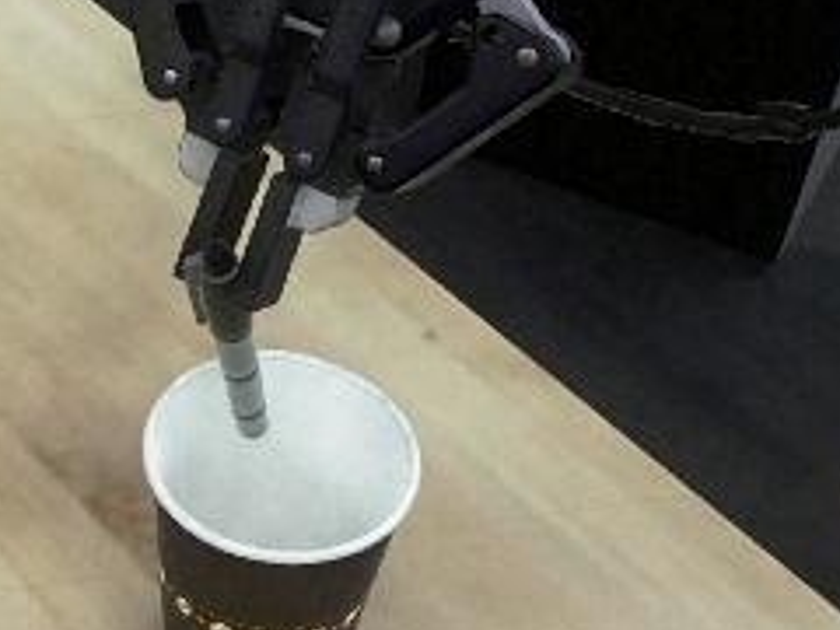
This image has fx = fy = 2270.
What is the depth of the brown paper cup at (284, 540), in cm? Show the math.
True span ≈ 7.3 cm
Endpoints: (158, 540), (391, 540)
Apparent span = 391 - 158 = 233 px
Depth = focal length × true span / apparent span = 2270 × 7.3 / 233 = 71.1 cm
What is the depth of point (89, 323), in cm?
90.7
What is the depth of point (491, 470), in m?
0.859
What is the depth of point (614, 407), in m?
2.103
